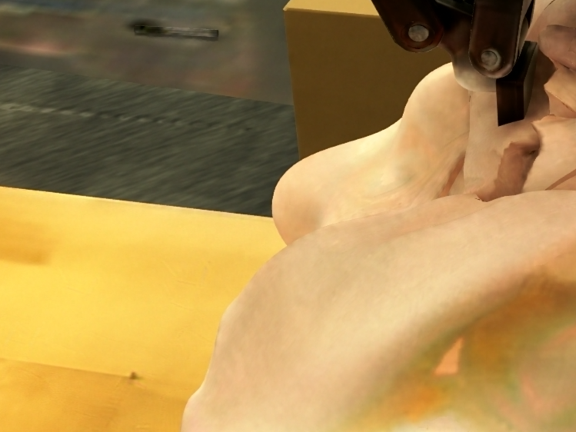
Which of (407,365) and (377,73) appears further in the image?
(377,73)

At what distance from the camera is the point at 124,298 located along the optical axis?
2.396 feet

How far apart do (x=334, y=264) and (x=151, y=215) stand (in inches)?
18.61

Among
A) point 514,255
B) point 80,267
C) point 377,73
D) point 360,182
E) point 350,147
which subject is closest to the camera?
point 514,255

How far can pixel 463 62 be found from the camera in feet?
1.14

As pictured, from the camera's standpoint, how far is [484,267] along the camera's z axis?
0.963ft

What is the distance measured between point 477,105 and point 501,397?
0.09 meters

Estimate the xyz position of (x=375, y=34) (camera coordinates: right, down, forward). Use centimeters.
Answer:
(7.5, -15.4, 114.5)

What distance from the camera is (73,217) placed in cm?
79.6

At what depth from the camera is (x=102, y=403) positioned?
0.66 m

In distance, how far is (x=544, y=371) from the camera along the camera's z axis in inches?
12.13

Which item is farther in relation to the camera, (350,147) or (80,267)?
(80,267)

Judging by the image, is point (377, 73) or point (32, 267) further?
point (377, 73)

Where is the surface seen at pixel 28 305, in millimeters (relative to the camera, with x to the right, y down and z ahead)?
(-140, 48, 731)

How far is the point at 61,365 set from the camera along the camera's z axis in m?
0.69

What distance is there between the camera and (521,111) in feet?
1.14

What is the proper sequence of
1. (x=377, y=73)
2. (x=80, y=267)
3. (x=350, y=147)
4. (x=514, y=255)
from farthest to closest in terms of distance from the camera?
(x=377, y=73), (x=80, y=267), (x=350, y=147), (x=514, y=255)

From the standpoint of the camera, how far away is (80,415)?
658mm

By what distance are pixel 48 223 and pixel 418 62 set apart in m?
0.45

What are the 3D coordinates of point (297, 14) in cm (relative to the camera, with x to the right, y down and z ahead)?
(0.9, -17.4, 116.0)

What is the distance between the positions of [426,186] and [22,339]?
0.36 meters

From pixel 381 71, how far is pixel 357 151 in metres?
0.71

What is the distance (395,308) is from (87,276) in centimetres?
46.8
